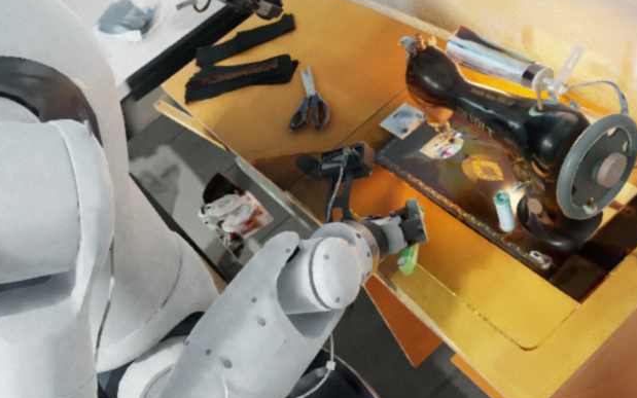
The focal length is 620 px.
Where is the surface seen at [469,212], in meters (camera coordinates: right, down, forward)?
(0.218, 0.019, 0.893)

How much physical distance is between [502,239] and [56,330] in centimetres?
60.0

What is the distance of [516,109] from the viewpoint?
0.734 meters

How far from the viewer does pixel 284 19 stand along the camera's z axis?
4.614 feet

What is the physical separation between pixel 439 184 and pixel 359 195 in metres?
0.131

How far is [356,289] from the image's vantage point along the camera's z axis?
63.7cm

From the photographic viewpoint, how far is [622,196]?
2.690ft

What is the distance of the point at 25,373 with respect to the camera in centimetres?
42.1

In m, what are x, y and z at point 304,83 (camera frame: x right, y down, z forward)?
(-0.028, -0.227, 1.224)

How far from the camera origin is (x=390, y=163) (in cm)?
101.1

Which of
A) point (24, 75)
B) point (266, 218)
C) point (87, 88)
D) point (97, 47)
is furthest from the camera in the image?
point (266, 218)

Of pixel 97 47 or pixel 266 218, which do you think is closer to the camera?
pixel 97 47

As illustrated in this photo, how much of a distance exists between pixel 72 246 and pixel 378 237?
0.387 m

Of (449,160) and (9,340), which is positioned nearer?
(9,340)

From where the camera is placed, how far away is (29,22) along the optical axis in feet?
1.731

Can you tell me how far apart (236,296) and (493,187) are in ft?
1.540

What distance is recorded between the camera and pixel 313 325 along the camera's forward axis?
654 millimetres

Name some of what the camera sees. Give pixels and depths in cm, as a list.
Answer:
- sewing machine handwheel (601,165): 67.3 cm
